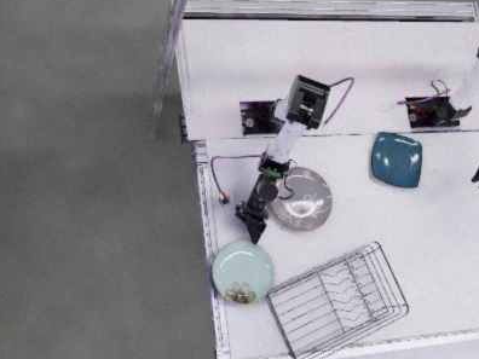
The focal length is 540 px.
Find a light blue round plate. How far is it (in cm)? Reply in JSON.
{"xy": [241, 264], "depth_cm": 168.2}
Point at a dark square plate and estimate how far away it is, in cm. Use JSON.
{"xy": [387, 154], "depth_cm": 187.1}
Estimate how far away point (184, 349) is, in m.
2.35
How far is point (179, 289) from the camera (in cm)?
239.7
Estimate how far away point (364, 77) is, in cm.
191.4
